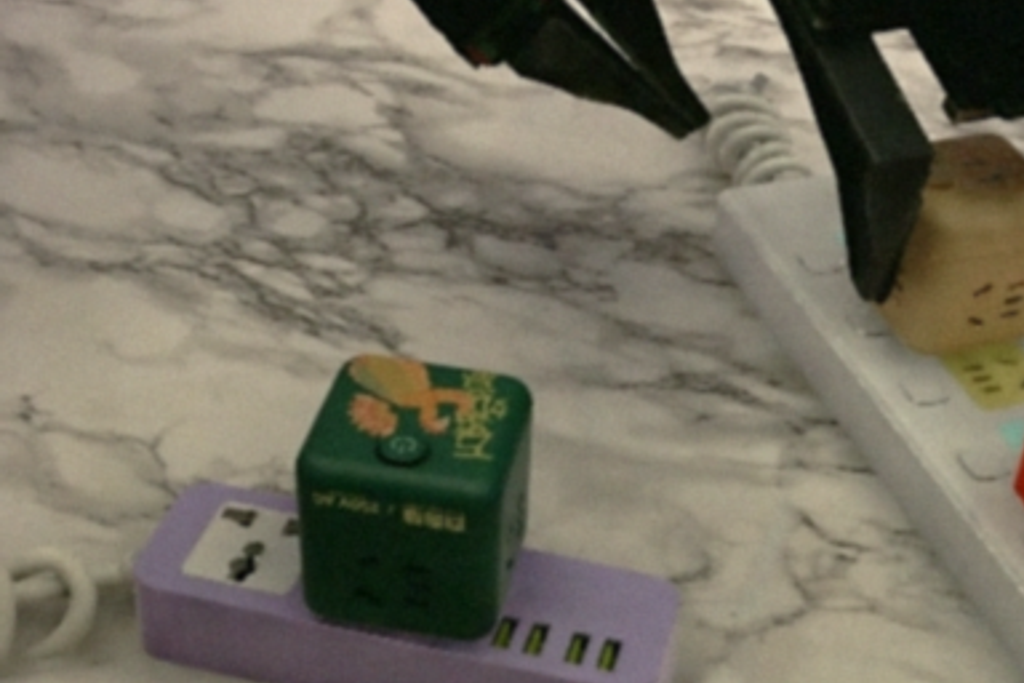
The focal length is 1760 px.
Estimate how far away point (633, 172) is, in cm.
78.2
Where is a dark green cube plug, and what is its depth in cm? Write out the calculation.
Position in the image: (425, 526)
Endpoints: (390, 629), (432, 363)
Size in pixels = sqrt((432 - 390)^2 + (629 - 363)^2) = 269 px
Physical size: about 7.7 cm
Distance from the camera = focal length * physical size / size in pixels = 1760 * 7.7 / 269 = 50.4 cm
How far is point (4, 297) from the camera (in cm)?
66.8
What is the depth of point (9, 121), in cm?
76.7
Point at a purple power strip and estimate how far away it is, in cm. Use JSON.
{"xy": [556, 681], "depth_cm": 50.3}
